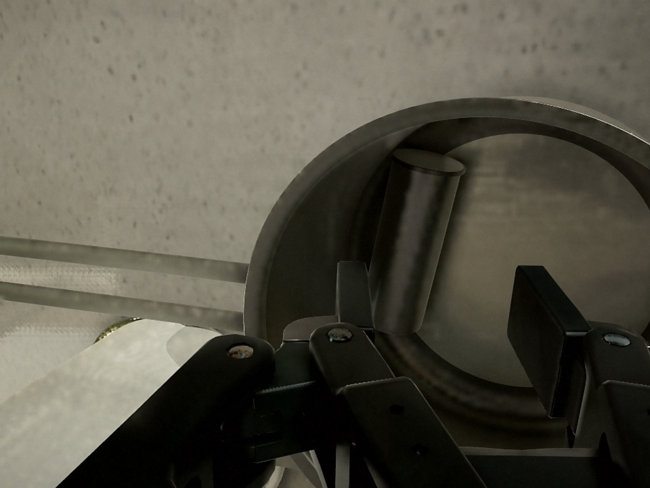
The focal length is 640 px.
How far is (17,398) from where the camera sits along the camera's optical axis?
31.0 cm

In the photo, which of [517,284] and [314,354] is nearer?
[314,354]

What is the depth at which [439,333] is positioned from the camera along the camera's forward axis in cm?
32.1

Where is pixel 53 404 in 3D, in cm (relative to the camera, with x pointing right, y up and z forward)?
(-12.7, -7.5, 30.1)

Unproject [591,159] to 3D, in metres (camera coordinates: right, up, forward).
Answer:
(0.114, 0.036, 0.270)

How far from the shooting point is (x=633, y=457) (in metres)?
0.085

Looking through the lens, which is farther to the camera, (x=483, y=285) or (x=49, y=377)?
(x=49, y=377)

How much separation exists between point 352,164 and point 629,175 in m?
0.121

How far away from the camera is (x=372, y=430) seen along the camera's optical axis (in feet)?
0.292

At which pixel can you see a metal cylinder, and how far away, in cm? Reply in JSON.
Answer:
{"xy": [410, 228], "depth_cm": 27.7}

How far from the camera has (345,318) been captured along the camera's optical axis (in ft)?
0.438

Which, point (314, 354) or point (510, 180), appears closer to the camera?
point (314, 354)

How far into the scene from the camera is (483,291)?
1.002 feet

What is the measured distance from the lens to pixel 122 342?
0.355 meters

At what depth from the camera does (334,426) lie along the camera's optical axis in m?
0.122

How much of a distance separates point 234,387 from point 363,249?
0.218m

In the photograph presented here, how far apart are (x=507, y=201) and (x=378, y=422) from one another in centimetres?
21.7

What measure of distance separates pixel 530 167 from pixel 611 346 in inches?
6.80
